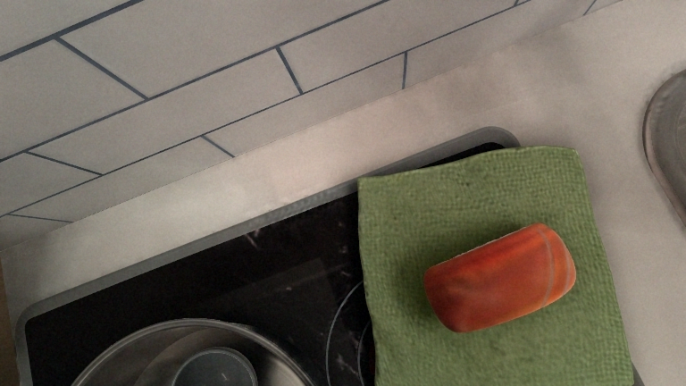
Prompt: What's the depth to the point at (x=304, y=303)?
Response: ~18 centimetres

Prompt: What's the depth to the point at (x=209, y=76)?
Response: ~13 centimetres

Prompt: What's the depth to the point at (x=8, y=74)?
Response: ~10 centimetres

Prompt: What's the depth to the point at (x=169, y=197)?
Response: ~20 centimetres

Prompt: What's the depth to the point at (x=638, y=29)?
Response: ~19 centimetres

